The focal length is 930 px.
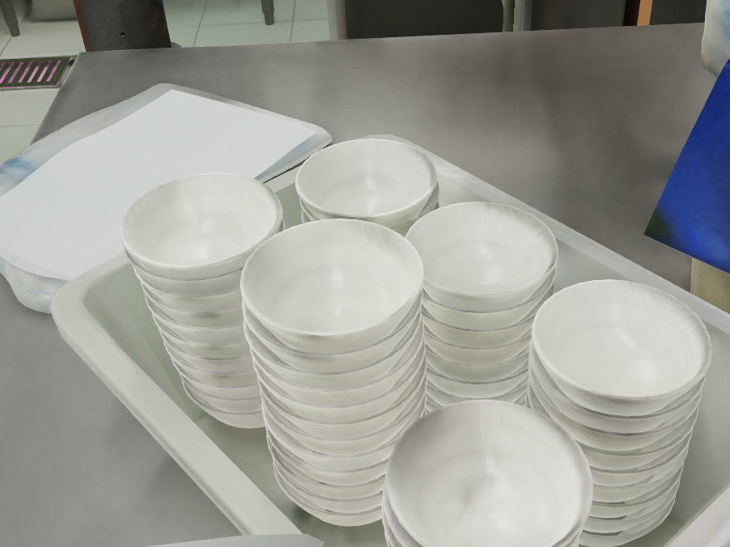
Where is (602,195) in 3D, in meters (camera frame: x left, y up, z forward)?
(-0.175, 0.058, 0.687)

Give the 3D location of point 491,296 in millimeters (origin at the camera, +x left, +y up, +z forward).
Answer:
(-57, -10, 418)

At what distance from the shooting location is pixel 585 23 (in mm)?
1551

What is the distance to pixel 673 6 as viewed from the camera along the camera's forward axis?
1.074 metres

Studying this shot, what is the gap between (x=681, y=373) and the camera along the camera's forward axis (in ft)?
1.300

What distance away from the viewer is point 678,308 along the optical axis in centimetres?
40.7

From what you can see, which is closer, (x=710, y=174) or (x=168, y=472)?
(x=710, y=174)

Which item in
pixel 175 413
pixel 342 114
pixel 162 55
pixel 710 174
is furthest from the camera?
pixel 162 55

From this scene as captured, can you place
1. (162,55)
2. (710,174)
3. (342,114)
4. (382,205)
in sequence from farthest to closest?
(162,55) → (342,114) → (382,205) → (710,174)

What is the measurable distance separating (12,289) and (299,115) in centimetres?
28.8

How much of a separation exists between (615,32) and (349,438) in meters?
0.639

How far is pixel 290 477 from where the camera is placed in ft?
1.423

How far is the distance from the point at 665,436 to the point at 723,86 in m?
0.166

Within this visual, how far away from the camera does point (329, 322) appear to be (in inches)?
15.24

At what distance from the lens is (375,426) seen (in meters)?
0.387

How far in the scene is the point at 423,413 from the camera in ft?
1.384

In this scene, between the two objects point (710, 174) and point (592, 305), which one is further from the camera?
point (710, 174)

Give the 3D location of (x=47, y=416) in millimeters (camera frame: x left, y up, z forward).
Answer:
(185, -83, 545)

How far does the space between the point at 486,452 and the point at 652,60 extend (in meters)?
0.588

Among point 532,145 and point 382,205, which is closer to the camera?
point 382,205

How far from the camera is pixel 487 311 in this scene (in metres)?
0.423

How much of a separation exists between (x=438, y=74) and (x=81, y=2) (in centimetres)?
45.7

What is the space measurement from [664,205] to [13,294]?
42.5 cm
